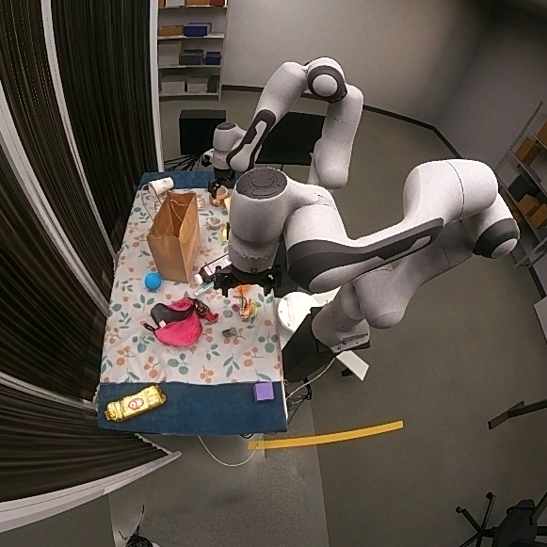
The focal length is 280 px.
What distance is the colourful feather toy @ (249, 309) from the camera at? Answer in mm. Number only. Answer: 880
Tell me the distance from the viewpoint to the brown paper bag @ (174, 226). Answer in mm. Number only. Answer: 1027
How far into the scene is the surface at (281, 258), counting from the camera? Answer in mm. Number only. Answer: 1417
